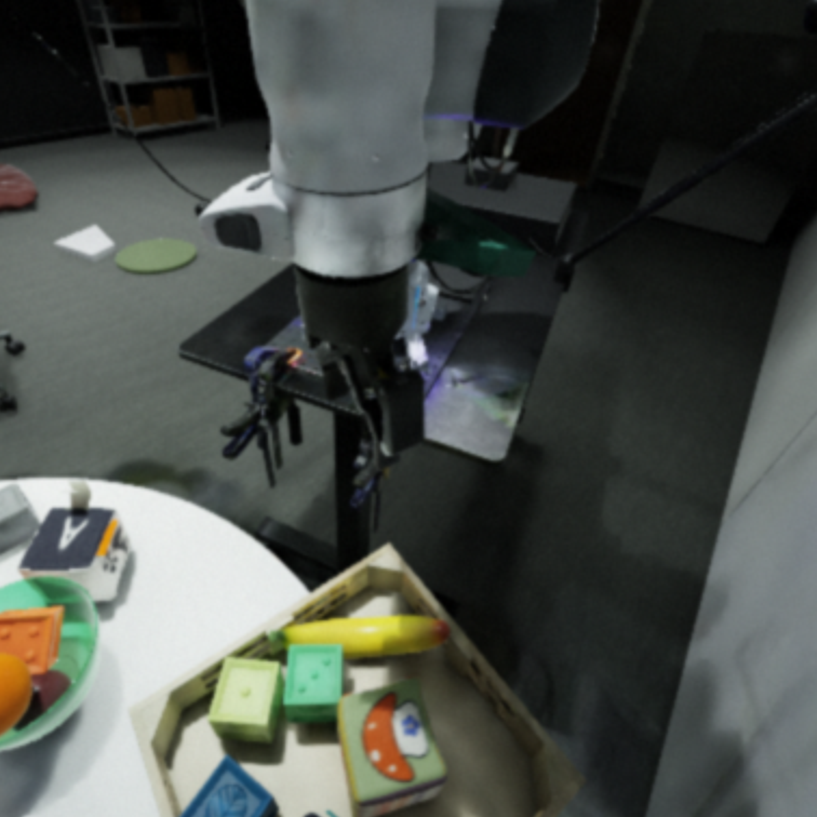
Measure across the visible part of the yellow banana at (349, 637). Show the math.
Real size ≈ 17.3 cm
Edges: (281, 641), (449, 633)
Size in the image = √((449 − 281)² + (641 − 633)²) = 168 px
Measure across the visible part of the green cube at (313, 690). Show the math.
Real size ≈ 7.4 cm
Edges: (313, 644), (313, 721)
Size in the image = 721 − 644 = 77 px
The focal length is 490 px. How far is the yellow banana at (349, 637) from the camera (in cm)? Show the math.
Distance from the camera = focal length × real size / size in the image = 490 × 17.3 / 168 = 50.5 cm
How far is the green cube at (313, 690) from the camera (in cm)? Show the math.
Distance from the camera = focal length × real size / size in the image = 490 × 7.4 / 77 = 47.1 cm
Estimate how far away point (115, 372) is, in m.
2.078
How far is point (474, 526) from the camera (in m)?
1.560
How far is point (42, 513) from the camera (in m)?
0.663
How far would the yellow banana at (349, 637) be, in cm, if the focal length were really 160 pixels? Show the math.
Distance from the camera = focal length × real size / size in the image = 160 × 17.3 / 168 = 16.5 cm
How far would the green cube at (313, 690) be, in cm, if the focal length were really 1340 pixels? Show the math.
Distance from the camera = focal length × real size / size in the image = 1340 × 7.4 / 77 = 128.8 cm
